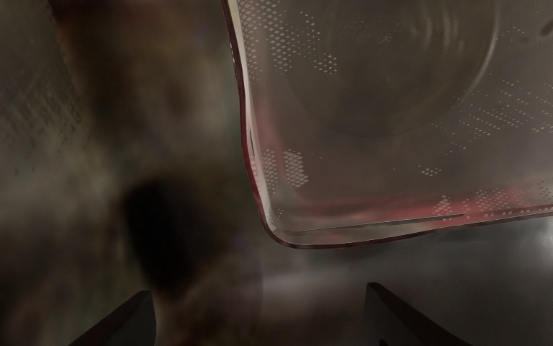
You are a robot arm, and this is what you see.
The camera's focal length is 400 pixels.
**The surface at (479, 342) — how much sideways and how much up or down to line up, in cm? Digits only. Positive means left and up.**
(-15.3, -14.5)

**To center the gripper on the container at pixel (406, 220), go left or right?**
right

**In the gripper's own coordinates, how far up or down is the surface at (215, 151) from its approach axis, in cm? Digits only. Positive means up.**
-1.6

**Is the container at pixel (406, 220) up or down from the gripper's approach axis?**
down

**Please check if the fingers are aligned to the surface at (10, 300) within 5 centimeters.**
No

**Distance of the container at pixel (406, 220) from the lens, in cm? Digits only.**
27.0

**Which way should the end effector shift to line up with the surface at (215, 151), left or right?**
left

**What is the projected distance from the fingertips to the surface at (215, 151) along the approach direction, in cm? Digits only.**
16.1

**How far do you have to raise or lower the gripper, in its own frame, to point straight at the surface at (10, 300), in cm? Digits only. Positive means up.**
-2.8

